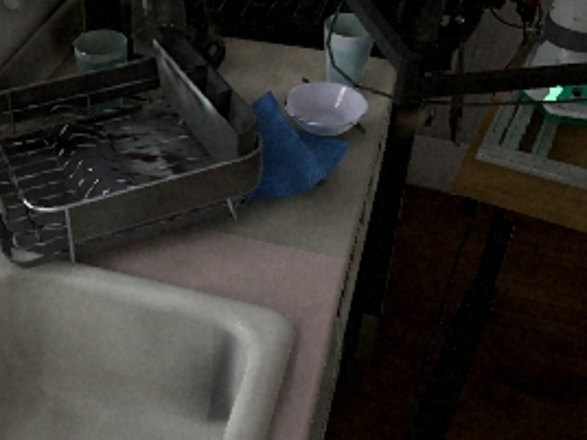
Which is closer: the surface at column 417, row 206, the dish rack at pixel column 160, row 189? dish rack at pixel column 160, row 189
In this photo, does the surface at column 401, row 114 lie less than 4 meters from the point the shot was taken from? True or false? true
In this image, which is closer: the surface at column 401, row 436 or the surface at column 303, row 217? surface at column 303, row 217
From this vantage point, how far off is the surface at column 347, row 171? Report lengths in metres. 1.34
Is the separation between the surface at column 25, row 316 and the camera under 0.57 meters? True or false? false
